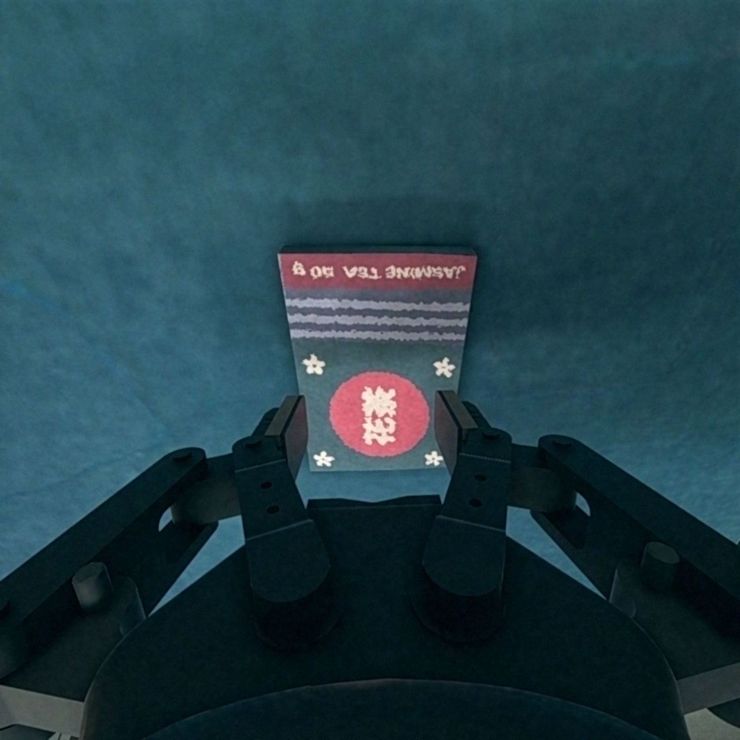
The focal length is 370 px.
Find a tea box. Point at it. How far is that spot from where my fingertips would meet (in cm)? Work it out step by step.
Where the fingertips would meet: pixel (370, 417), depth ≈ 15.3 cm
Tea box: pixel (411, 347), depth ≈ 20.5 cm
Forward = object depth − fingertip depth = 20.5 − 15.3 = 5.2 cm
Right of the fingertips ≈ 2.2 cm
Down from the fingertips ≈ -3.2 cm
Straight-line distance = √(forward² + right² + down²) = √(5.2² + 2.2² + (-3.2)²) = 6.5 cm
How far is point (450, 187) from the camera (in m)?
0.179
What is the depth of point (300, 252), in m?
0.178
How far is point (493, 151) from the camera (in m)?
0.171
